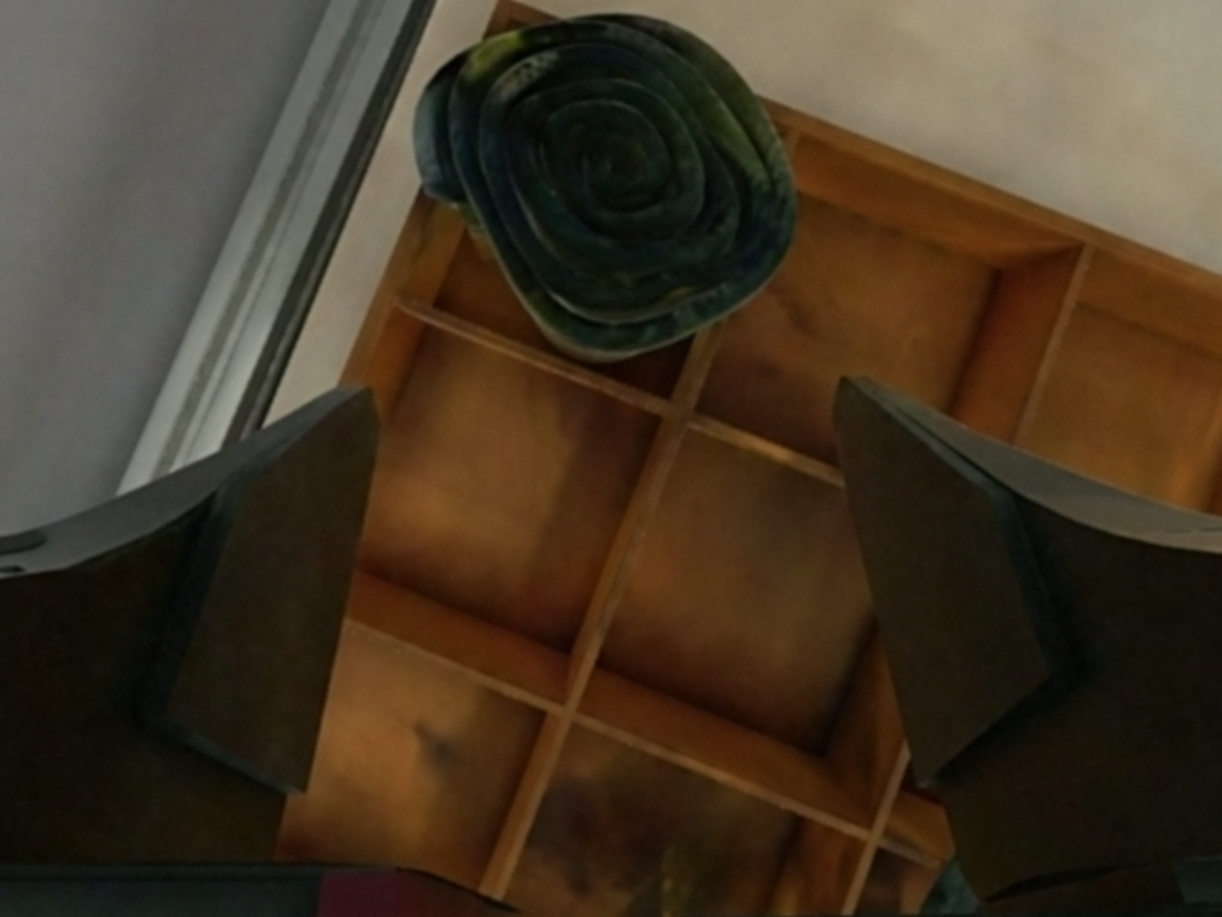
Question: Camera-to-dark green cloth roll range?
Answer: Approximately 7.5 inches.

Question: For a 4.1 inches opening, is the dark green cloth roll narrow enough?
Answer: Yes.

